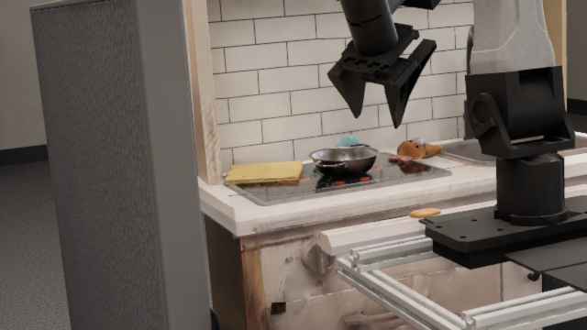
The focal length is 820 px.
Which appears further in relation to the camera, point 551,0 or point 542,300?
point 551,0

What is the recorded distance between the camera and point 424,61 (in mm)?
1086

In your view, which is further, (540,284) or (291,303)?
(540,284)

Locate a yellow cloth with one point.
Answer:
[252, 172]

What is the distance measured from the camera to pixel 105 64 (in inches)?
36.19

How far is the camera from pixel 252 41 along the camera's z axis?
1.22m

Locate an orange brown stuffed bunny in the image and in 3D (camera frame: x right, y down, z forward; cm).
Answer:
(422, 151), at (19.1, -2.0, 121.9)

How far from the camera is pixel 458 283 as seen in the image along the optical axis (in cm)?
109.4

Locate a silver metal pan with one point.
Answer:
[335, 158]

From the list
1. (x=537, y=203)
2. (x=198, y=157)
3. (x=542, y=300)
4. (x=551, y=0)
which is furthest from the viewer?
(x=551, y=0)

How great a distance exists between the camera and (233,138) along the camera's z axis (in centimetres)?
123.1

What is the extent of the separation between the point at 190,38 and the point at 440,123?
17.85 inches

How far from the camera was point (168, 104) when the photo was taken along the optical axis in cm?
75.4

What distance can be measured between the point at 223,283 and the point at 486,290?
0.37m

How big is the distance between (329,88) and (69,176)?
490 mm

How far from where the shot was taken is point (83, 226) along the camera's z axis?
1330 mm

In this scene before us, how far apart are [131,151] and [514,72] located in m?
0.39

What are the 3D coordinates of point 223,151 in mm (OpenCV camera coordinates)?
(-105, -20, 1228)

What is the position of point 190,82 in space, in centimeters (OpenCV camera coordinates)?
(-14.9, -11.9, 119.3)

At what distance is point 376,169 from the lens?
116.5 cm
